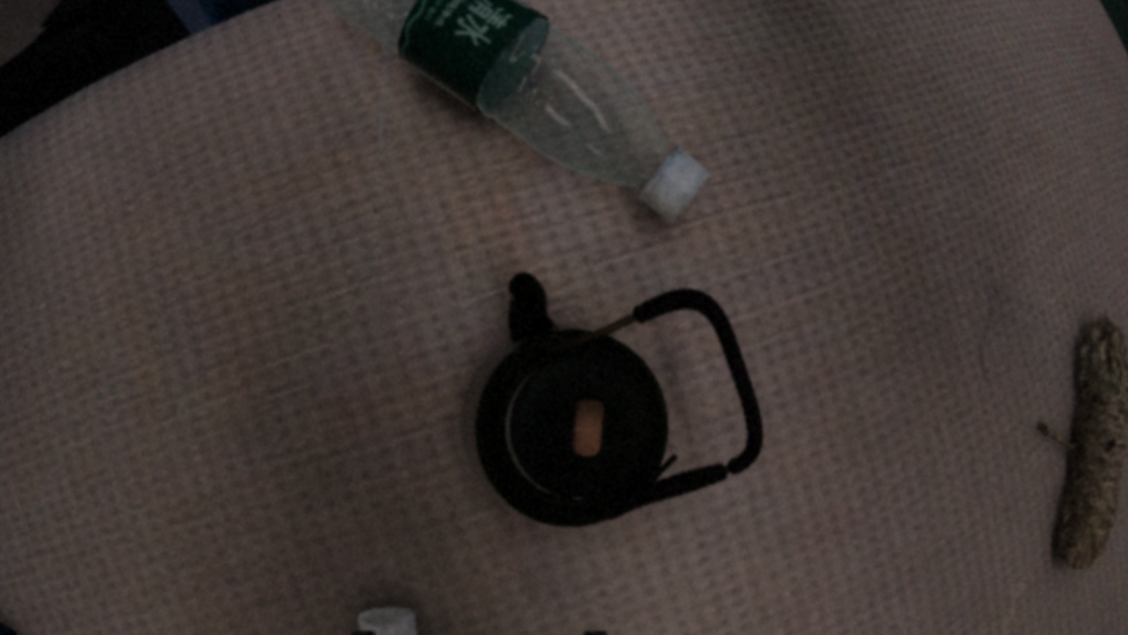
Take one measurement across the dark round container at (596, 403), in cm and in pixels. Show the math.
Real size ≈ 12.8 cm
Endpoints: (466, 391), (761, 420)
Size in the image = sqrt((761 - 466)^2 + (420 - 391)^2) = 296 px
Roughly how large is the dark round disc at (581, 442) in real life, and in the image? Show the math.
Real size ≈ 6.1 cm
Endpoints: (581, 353), (581, 499)
Size in the image = 499 - 353 = 146 px
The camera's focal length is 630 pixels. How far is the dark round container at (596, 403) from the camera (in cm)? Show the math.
Depth = focal length * real size / size in the image = 630 * 12.8 / 296 = 27.2 cm
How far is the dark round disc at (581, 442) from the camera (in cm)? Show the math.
Depth = focal length * real size / size in the image = 630 * 6.1 / 146 = 26.3 cm
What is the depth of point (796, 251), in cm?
32.5
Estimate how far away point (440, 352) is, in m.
0.317
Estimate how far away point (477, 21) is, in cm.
26.8
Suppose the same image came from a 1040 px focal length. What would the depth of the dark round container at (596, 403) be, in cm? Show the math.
Depth = focal length * real size / size in the image = 1040 * 12.8 / 296 = 45.0 cm
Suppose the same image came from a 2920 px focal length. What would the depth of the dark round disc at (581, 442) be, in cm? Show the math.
Depth = focal length * real size / size in the image = 2920 * 6.1 / 146 = 122.0 cm
